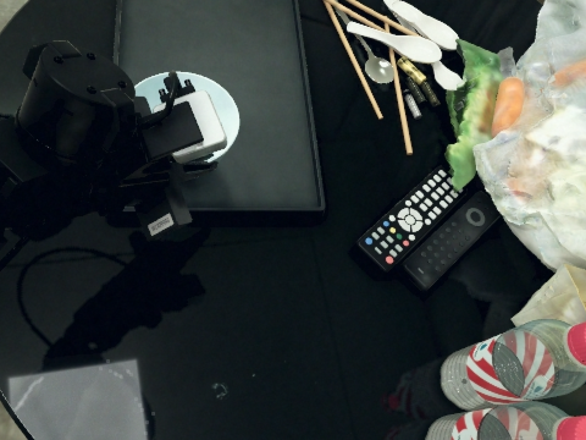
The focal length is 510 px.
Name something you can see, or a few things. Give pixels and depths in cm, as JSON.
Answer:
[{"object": "wooden chopstick", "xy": [405, 136], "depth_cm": 66.2}, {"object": "water bottle", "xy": [526, 370], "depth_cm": 40.0}, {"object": "plain black remote control", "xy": [475, 220], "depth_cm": 61.7}]

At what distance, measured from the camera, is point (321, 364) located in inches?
20.57

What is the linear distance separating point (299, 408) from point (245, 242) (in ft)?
0.593

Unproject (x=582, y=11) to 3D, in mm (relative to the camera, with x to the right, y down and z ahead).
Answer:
(412, -296, 731)

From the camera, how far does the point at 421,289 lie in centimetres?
57.0

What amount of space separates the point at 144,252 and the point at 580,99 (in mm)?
533

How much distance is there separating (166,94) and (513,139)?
0.414 m

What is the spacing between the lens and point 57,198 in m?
0.343

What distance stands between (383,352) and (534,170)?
0.261 meters

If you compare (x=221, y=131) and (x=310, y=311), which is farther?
(x=310, y=311)

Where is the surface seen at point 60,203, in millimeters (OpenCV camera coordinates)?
(-157, -11, 347)

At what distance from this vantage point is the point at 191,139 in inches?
14.11

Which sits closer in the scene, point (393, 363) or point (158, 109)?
point (158, 109)

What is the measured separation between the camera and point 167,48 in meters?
0.648

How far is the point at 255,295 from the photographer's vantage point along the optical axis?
1.772ft

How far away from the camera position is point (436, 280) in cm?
57.7

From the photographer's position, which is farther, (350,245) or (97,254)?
(350,245)

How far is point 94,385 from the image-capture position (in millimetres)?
474
